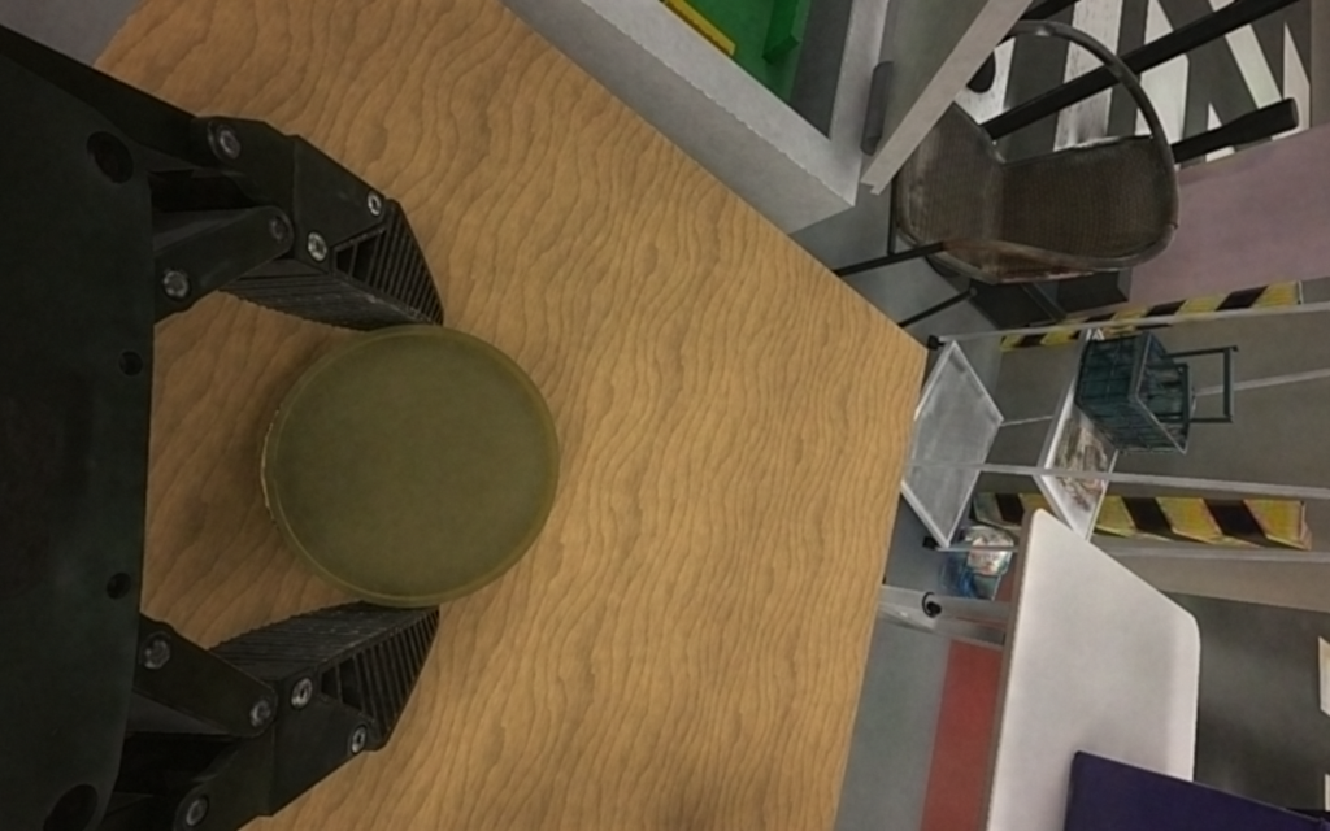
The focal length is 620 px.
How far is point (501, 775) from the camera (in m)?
0.21
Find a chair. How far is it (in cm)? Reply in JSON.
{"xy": [953, 207], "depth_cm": 139.1}
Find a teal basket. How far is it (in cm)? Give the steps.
Pixel: (1144, 426)
Endpoints: (1150, 452), (1158, 338)
Apparent size = √((1158 - 1150)² + (452 - 338)²) = 114 px
Actual size ≈ 29.3 cm
Depth = focal length · actual size / apparent size = 620 · 29.3 / 114 = 159.4 cm
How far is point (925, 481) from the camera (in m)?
1.79
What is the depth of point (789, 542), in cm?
29.3
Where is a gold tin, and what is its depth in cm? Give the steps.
Pixel: (472, 461)
Endpoints: (309, 569), (516, 362)
Apparent size = √((516 - 309)² + (569 - 362)²) = 293 px
Actual size ≈ 7.4 cm
Depth = focal length · actual size / apparent size = 620 · 7.4 / 293 = 15.7 cm
